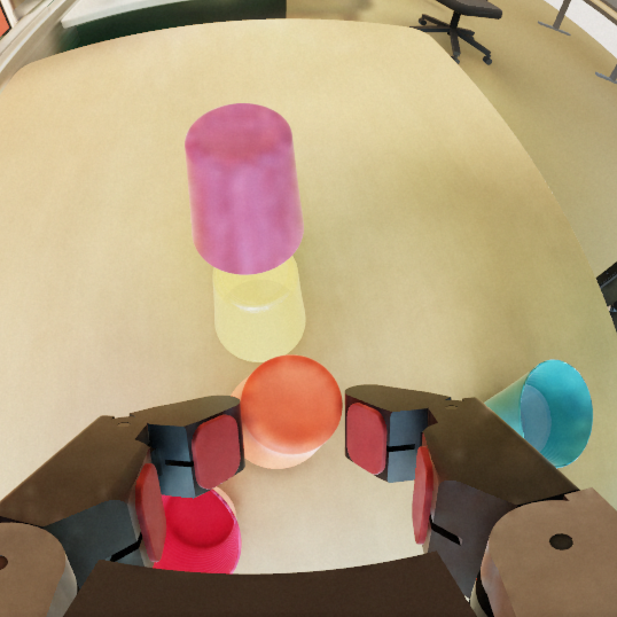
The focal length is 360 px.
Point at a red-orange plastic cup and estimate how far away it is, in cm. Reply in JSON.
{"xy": [289, 401], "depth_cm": 18.1}
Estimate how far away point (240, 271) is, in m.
0.22
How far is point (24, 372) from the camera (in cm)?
27.5
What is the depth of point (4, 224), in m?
0.35
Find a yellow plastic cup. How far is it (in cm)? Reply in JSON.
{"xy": [274, 323], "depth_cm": 23.5}
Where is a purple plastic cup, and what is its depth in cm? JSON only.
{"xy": [257, 192], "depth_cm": 17.0}
